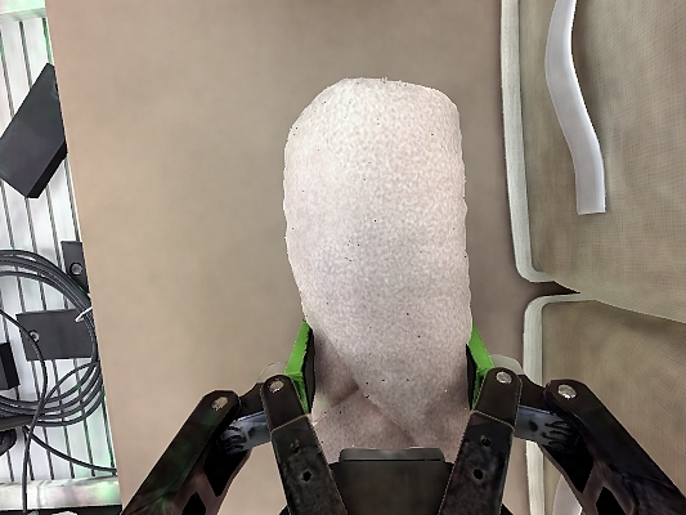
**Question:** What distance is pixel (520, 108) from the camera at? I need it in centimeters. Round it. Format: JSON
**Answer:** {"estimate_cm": 19}

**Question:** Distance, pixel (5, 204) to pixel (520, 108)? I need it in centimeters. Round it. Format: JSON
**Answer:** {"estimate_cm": 59}

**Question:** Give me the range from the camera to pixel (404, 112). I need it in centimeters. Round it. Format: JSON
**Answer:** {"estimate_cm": 11}

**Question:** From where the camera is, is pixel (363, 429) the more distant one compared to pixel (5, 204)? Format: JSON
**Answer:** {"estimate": false}

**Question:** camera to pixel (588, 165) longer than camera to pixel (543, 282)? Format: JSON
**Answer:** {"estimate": false}

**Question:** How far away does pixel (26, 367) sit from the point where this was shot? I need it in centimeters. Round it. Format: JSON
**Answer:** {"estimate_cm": 44}

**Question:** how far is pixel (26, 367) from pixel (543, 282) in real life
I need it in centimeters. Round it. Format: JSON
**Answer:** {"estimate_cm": 62}

